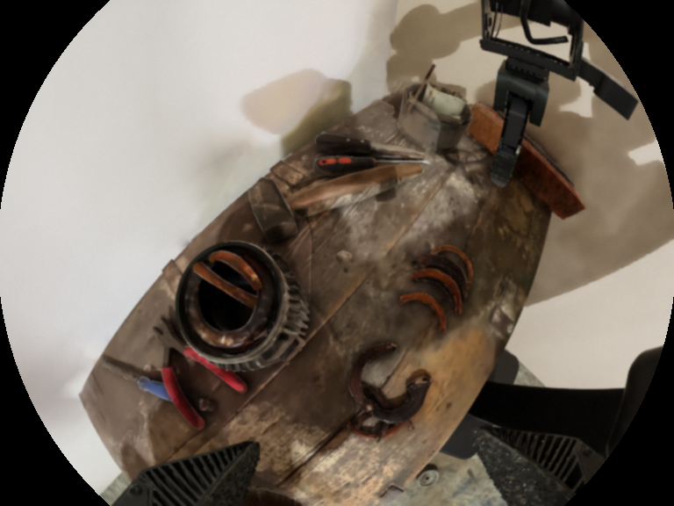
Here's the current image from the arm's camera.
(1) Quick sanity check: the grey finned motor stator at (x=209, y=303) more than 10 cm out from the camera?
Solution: yes
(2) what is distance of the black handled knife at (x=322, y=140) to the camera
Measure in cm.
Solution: approx. 39.9 cm
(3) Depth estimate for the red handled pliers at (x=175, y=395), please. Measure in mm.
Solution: approx. 228 mm
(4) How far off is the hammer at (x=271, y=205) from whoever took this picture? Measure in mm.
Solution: approx. 328 mm
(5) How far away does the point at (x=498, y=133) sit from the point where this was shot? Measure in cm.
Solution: approx. 38.3 cm
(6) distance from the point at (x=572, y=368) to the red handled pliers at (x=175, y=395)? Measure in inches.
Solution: approx. 66.0 in
